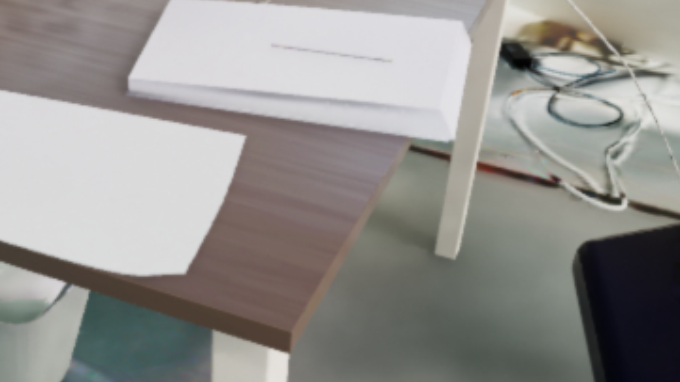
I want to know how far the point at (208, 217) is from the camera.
30.0 inches.
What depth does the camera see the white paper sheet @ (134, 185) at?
31.1 inches.
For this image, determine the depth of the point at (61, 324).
56.9 inches.
